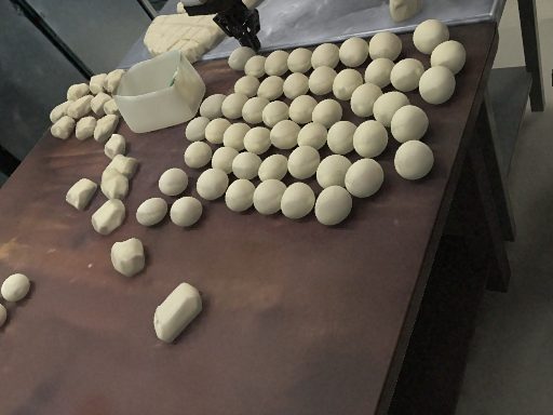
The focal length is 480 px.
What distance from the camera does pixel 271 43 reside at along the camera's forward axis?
3.759 feet

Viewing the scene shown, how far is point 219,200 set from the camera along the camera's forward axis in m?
0.897

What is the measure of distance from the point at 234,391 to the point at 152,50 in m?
1.024

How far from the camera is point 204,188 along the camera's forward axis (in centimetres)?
87.9

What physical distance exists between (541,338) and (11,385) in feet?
4.088

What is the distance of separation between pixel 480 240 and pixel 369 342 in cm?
73.8

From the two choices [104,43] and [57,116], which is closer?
[57,116]

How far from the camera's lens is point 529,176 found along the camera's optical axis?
5.174ft

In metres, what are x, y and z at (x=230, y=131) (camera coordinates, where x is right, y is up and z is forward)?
(-0.088, 0.147, 0.932)

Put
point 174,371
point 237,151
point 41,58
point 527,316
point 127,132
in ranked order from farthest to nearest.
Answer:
1. point 41,58
2. point 527,316
3. point 127,132
4. point 237,151
5. point 174,371

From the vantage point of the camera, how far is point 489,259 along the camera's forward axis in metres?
1.275

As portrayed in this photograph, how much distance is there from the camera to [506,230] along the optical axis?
1438mm

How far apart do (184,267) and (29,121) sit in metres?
1.621

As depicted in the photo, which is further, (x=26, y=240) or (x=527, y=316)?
(x=527, y=316)

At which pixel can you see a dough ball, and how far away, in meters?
[304, 59], 0.984 meters

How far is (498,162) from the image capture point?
47.91 inches

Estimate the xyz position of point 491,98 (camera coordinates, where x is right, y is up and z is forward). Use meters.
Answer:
(0.712, 0.359, 1.599)

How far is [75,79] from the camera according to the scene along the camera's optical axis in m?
2.255
